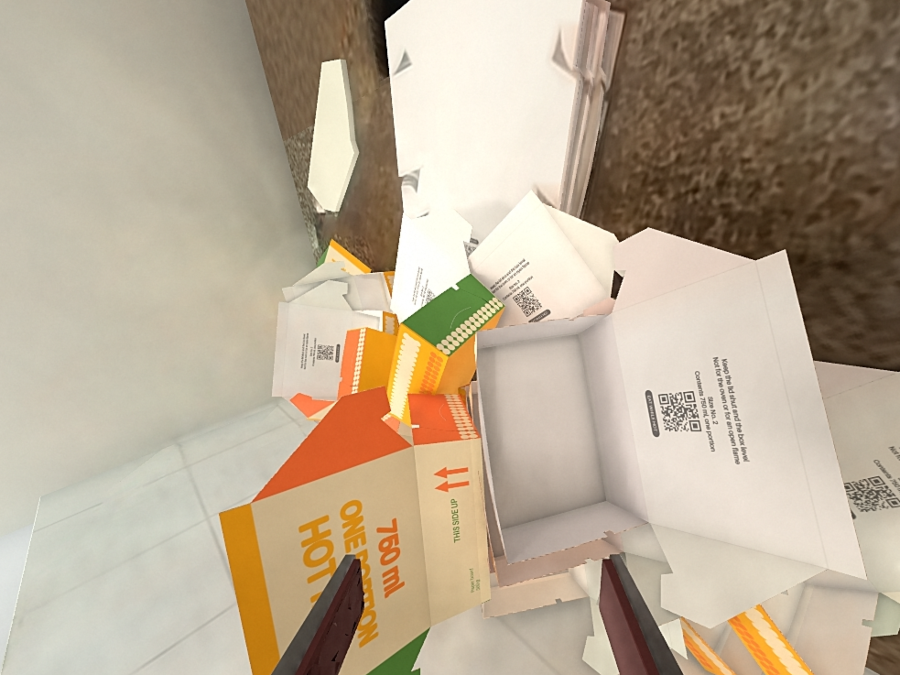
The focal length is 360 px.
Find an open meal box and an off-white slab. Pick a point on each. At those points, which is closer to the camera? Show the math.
Open meal box: at (583, 403), depth ≈ 33.8 cm
Off-white slab: at (336, 171), depth ≈ 69.1 cm
Comparison: 33.8 < 69.1
Closer to the camera: open meal box
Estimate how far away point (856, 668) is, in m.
0.271
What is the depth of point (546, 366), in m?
0.335
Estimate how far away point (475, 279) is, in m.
0.408
